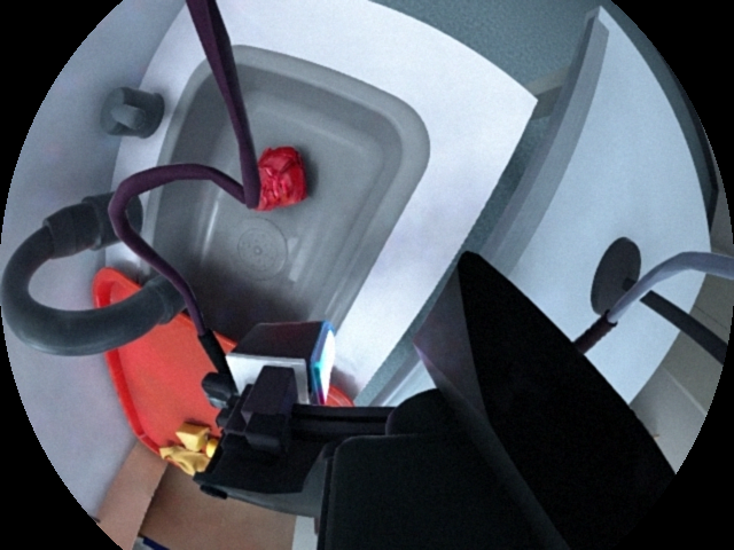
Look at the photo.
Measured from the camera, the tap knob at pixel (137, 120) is 78 mm away.
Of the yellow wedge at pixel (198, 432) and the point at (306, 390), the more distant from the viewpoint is the yellow wedge at pixel (198, 432).
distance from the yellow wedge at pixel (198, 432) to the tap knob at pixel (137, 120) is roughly 312 mm
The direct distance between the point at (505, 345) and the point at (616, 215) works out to 230 mm.
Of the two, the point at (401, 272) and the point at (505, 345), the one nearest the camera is the point at (505, 345).
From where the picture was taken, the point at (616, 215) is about 135 mm away.
